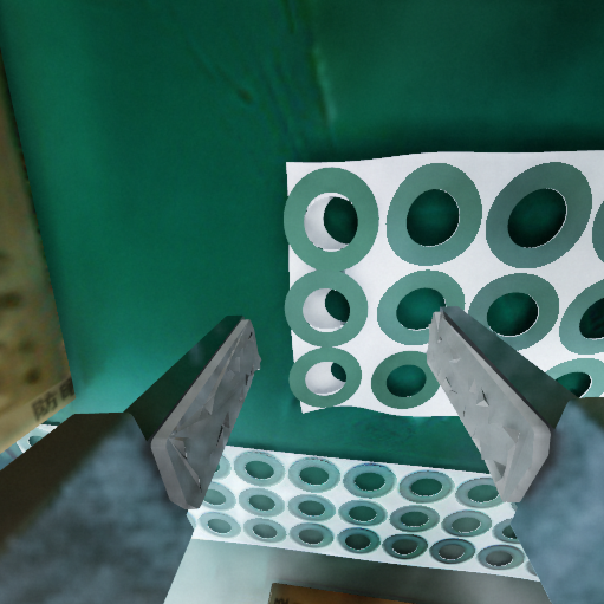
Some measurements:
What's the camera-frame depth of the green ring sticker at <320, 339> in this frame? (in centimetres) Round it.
11 cm.
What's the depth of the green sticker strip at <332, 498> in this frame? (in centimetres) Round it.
17 cm.
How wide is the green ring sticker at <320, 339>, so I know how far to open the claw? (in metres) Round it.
0.03 m.
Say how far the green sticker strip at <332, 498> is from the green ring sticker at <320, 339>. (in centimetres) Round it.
12 cm.
